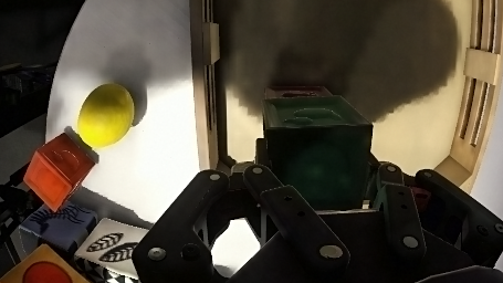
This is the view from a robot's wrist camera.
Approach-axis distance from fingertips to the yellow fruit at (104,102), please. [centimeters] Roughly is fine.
4 centimeters
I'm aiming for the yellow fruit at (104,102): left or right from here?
Left
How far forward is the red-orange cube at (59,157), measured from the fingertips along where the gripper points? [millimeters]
54 millimeters
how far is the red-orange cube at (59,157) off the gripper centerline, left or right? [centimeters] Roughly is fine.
23 centimeters left
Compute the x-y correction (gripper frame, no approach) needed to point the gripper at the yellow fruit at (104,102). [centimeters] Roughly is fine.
15 centimeters left, 2 centimeters up
